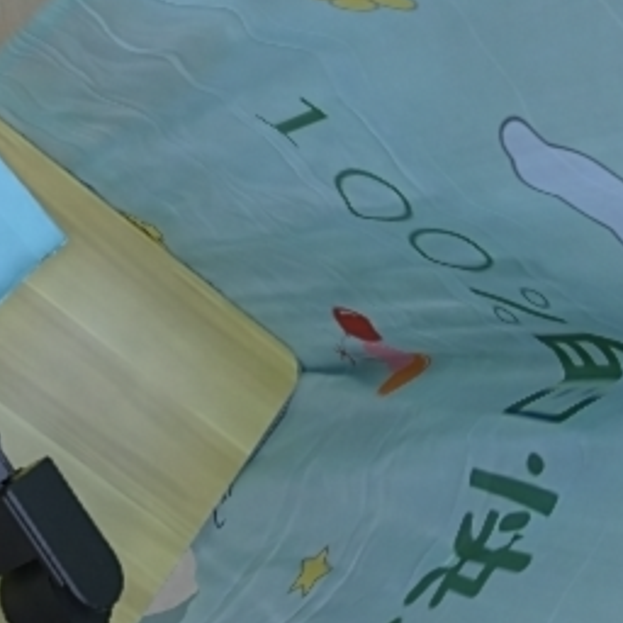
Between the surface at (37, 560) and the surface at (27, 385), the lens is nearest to the surface at (37, 560).
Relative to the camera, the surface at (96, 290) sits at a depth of 1.7 m.
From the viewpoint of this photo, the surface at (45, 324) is 1.7 m away.
